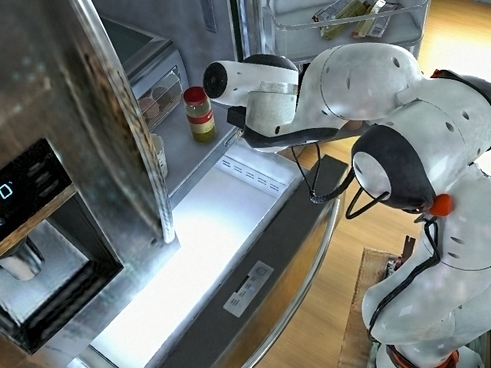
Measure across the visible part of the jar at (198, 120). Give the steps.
Real size ≈ 6.8 cm
Edge pixels: (188, 123), (213, 118)
Size in the image = √((213 − 188)² + (123 − 118)²) = 25 px
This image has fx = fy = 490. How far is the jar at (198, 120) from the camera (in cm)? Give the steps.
Distance = focal length × real size / size in the image = 490 × 6.8 / 25 = 133.3 cm
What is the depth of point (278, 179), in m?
1.452
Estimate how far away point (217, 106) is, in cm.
148.6
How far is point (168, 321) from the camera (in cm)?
129.8
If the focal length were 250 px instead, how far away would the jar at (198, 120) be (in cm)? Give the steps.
Distance = focal length × real size / size in the image = 250 × 6.8 / 25 = 68.0 cm
